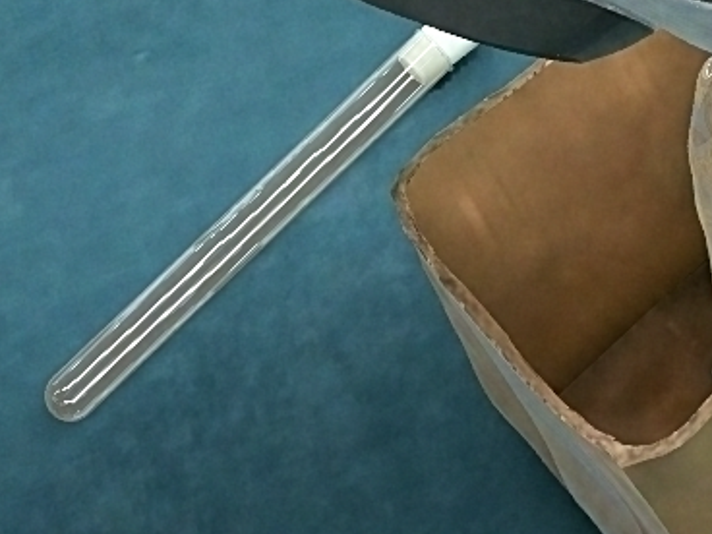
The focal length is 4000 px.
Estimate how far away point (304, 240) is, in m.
1.444
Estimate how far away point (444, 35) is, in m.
1.454
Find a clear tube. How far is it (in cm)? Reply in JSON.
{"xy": [231, 235], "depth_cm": 143.1}
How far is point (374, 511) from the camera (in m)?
1.372
